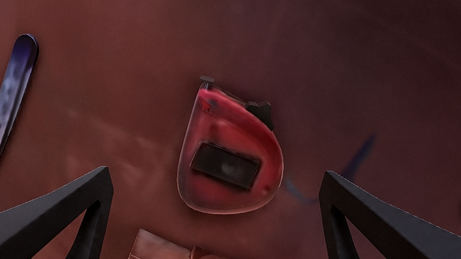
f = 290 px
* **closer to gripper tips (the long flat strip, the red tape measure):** the red tape measure
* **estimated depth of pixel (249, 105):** 14.9cm
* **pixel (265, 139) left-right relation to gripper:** right
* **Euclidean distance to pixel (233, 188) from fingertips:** 3.7cm
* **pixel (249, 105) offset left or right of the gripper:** right by 1.6cm
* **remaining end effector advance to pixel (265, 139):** 3.2cm
